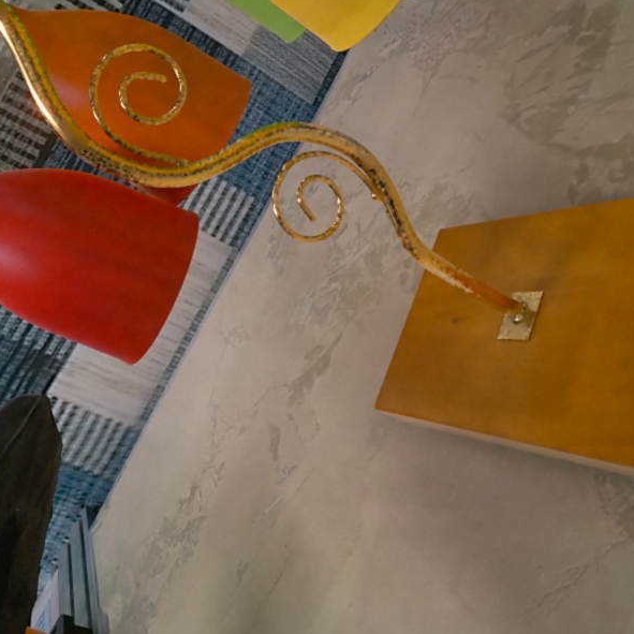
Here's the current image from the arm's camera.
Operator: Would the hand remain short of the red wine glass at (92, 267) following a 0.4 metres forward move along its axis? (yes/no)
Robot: No.
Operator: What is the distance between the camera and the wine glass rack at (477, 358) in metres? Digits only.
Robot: 0.393
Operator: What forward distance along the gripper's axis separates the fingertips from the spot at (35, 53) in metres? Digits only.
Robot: 0.195
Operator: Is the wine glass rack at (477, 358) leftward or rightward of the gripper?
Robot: right
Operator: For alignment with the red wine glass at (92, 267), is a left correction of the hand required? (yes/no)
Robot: Yes.
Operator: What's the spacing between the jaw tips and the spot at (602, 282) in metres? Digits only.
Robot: 0.258
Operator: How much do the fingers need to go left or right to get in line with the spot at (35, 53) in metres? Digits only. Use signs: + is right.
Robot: -0.119
